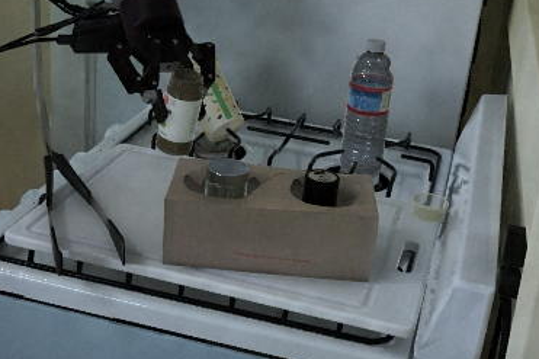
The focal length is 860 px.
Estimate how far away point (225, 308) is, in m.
0.897
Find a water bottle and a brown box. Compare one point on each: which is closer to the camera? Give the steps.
Water bottle: at (371, 140), depth ≈ 124.5 cm
Brown box: at (254, 227), depth ≈ 86.6 cm
Comparison: 86.6 < 124.5
Closer: brown box
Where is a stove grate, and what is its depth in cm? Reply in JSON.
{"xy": [298, 121], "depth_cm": 136.1}
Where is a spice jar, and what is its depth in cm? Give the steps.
Pixel: (182, 102)
Edges: (171, 155), (189, 68)
Size in pixels = √((189 - 171)² + (155 - 68)²) = 89 px
Real size ≈ 10.8 cm
Distance from the camera = focal length × real size / size in pixels = 860 × 10.8 / 89 = 104.4 cm
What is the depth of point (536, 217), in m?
0.633
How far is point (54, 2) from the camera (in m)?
1.109
